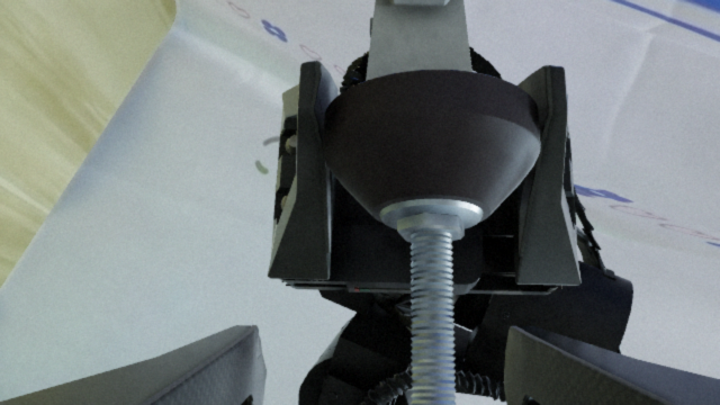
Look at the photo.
Estimate the distance from the camera to the point at (387, 129). -> about 14.9 centimetres
Forward distance along the tool axis, fingertips to the point at (462, 366)? -> about 16.8 centimetres
Which way, up or down in the wrist camera picture, should the jaws move so they point straight at the point at (462, 366)? -> down
How far ahead of your fingertips is the point at (362, 361), counting only the way the gripper faces? -> about 15.9 centimetres
Quick one: lateral offset from the jaws to the point at (362, 361)? -> left: 0.3 centimetres
Sideways distance, fingertips to the point at (462, 366)? -> right: 4.5 centimetres
Does the hand's line of travel pass the point at (387, 129) at a distance of 2 centimetres or less? -> no
